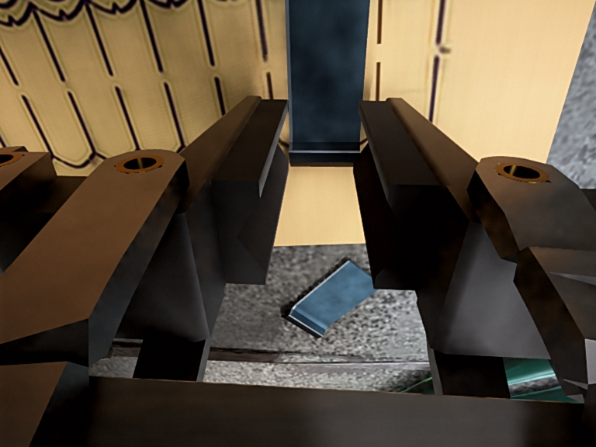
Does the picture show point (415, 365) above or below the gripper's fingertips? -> Below
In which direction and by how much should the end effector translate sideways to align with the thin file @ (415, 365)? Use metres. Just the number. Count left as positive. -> -0.061
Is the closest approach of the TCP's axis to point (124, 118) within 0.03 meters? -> No
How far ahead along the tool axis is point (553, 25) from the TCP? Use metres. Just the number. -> 0.016
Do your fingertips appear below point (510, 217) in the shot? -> No
